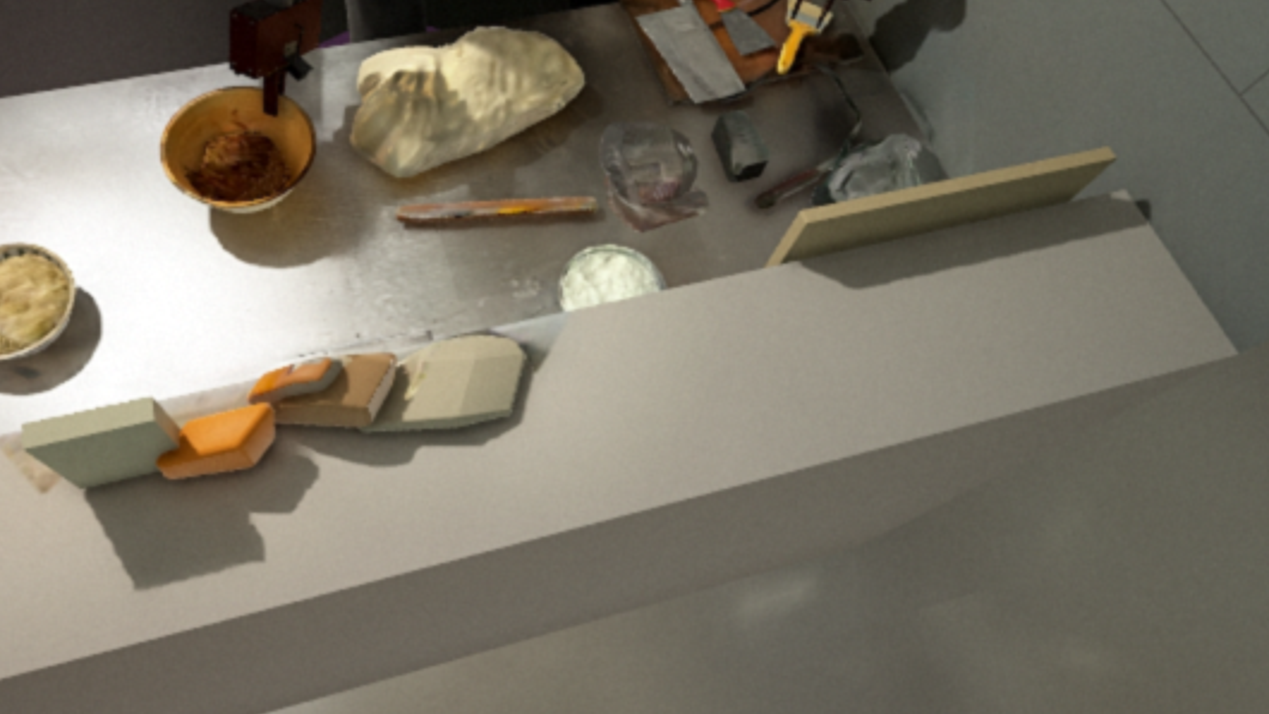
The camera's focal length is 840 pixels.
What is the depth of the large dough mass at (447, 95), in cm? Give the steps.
True size ≈ 36.4 cm
Edge pixels: (352, 129), (568, 52)
Apparent size = sqrt((568 - 352)^2 + (129 - 52)^2) = 229 px
Depth = focal length * true size / apparent size = 840 * 36.4 / 229 = 133.5 cm
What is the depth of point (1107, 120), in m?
1.093
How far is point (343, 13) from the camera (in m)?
2.550
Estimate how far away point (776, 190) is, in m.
1.341
